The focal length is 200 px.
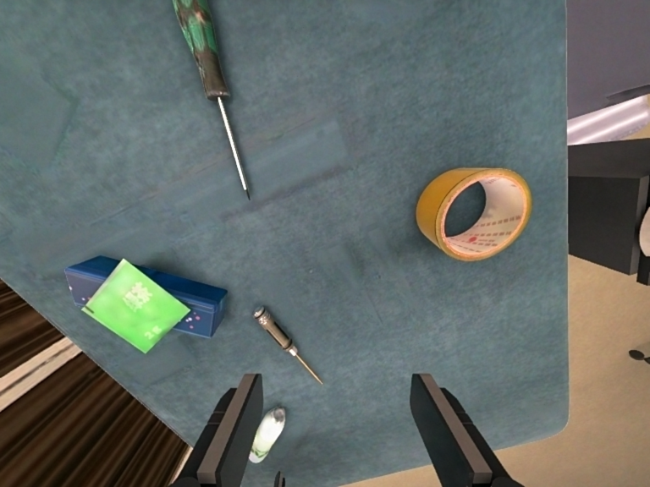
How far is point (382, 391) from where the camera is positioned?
1.164 ft

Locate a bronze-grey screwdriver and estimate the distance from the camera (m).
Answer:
[279, 339], 0.289 m

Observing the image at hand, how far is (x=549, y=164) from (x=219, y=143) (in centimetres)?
36.5

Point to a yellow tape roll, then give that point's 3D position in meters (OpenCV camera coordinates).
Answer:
(496, 231), at (0.186, -0.013, 0.223)

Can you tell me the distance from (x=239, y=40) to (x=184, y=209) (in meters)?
0.18

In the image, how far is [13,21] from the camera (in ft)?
0.59

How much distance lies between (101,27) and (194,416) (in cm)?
54.0

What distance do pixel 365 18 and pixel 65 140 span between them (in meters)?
0.32

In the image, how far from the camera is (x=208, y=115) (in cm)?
20.8

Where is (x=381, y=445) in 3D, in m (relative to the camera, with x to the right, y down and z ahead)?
(0.112, 0.405, 0.410)

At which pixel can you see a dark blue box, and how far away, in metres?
(215, 295), 0.261 metres

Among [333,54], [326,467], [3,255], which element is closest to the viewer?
[333,54]

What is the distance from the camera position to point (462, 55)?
7.67 inches

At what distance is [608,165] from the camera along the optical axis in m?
0.29

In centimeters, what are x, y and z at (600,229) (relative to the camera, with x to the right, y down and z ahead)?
(39.8, -2.0, 29.6)

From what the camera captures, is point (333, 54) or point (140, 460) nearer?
point (333, 54)

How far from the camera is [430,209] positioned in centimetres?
21.1

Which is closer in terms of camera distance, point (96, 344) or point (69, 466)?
point (96, 344)

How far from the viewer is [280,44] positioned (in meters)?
0.19

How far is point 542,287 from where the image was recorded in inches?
11.28

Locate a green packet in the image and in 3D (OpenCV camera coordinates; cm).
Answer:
[142, 303], at (-20.6, 6.7, 23.1)
